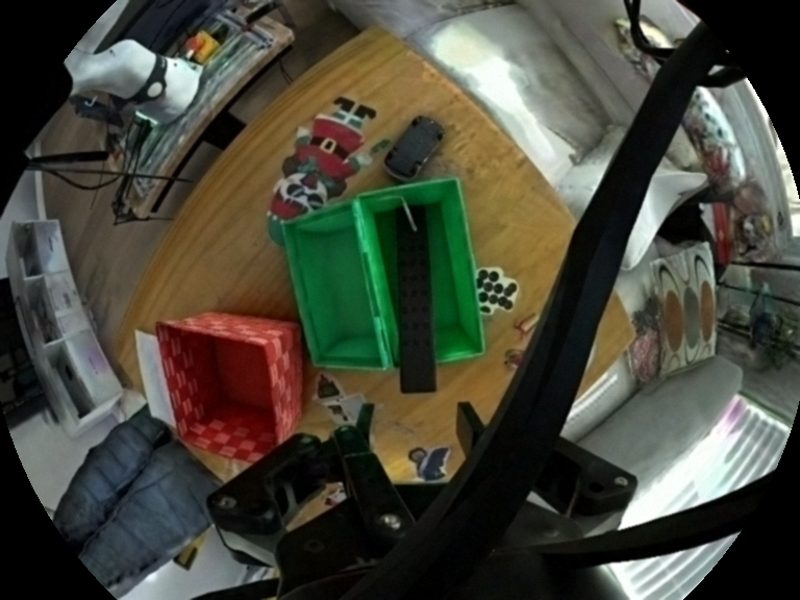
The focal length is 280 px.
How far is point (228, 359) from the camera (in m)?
0.282
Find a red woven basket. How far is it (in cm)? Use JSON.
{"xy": [238, 407], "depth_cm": 28.4}
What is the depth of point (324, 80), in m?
0.230
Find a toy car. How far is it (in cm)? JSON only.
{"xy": [415, 142], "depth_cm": 22.7}
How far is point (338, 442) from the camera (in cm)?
10.2
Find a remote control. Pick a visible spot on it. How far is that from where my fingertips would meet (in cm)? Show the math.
Where the fingertips would meet: at (415, 416), depth: about 15.8 cm
Remote control: at (410, 291), depth: about 22.5 cm
Forward = object depth - fingertip depth = 22.5 - 15.8 = 6.7 cm
Right of the fingertips: about -0.1 cm
Down from the fingertips: about -7.6 cm
Total distance = sqrt(forward^2 + right^2 + down^2) = sqrt(6.7^2 + (-0.1)^2 + (-7.6)^2) = 10.1 cm
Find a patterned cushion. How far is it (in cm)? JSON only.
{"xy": [692, 301], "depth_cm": 61.4}
